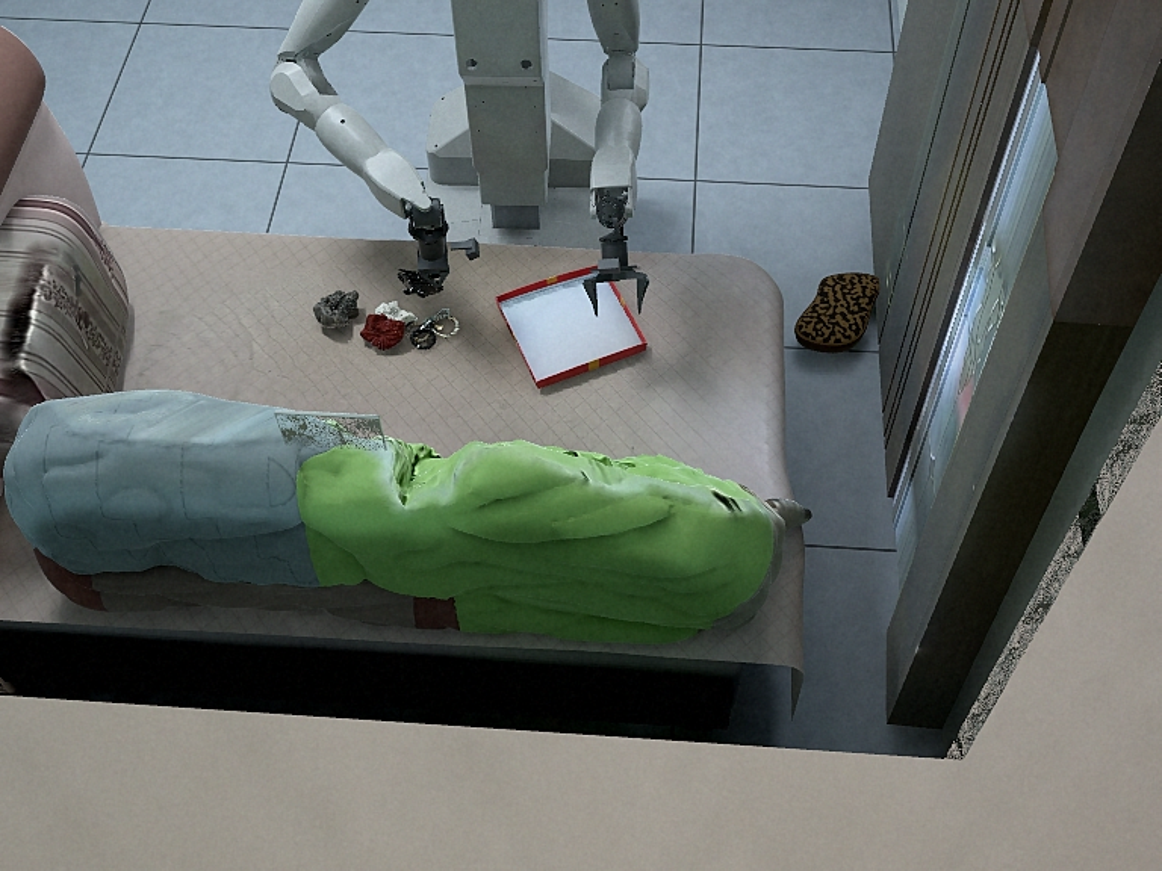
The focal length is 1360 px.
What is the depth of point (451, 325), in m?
3.143
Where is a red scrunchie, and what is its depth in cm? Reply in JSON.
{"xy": [388, 333], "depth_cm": 307.8}
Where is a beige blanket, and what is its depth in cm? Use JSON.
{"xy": [781, 511], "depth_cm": 273.2}
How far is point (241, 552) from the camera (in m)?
2.451
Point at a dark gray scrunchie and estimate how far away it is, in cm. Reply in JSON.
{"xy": [327, 315], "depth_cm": 309.5}
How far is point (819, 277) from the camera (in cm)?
372.1
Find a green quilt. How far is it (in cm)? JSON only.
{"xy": [498, 502], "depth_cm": 229.6}
